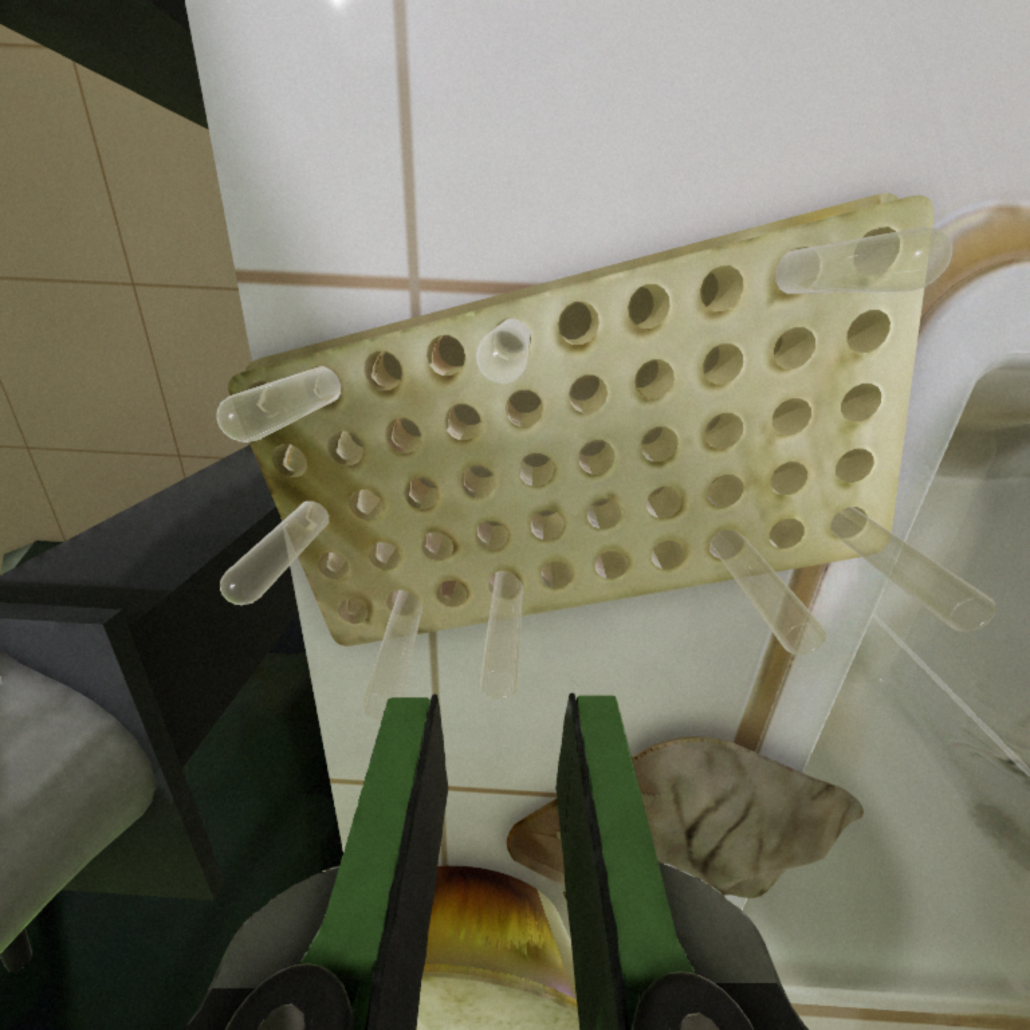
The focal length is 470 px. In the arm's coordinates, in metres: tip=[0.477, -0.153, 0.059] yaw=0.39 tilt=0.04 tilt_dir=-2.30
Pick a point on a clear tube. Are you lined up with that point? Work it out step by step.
Clear tube: at (495, 669)
Where the gripper would land: (518, 525)
Gap right in the image ≈ -0.006 m
Gap up in the image ≈ -0.021 m
Image right, in the arm's axes = (cos(yaw), sin(yaw)) = (cos(0.39), sin(0.39)) = (0.925, 0.380)
Image up, in the arm's axes = (-sin(yaw), cos(yaw)) = (-0.380, 0.925)
Move = gap right × image right + gap up × image up = -0.006 × (0.925, 0.380) + (-0.021) × (-0.380, 0.925) = (0.002, -0.022) m
Target = tip + move = (0.477, -0.153) + (0.002, -0.022) = (0.479, -0.175) m
Length of the move = √(0.002² + (-0.022)²) = 0.022 m
Lined up (within 0.02 m)? 0.022 ≥ 0.02, so no
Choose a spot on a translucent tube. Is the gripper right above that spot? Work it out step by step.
Translucent tube: at (859, 260)
Where the gripper would land: (518, 525)
Gap right in the image ≈ 0.074 m
Gap up in the image ≈ 0.082 m
Image right, in the arm's axes = (cos(yaw), sin(yaw)) = (cos(0.39), sin(0.39)) = (0.925, 0.380)
Image up, in the arm's axes = (-sin(yaw), cos(yaw)) = (-0.380, 0.925)
Move = gap right × image right + gap up × image up = 0.074 × (0.925, 0.380) + 0.082 × (-0.380, 0.925) = (0.037, 0.104) m
Target = tip + move = (0.477, -0.153) + (0.037, 0.104) = (0.514, -0.049) m
Length of the move = √(0.037² + 0.104²) = 0.110 m
Lined up (within 0.02 m)? 0.110 ≥ 0.02, so no
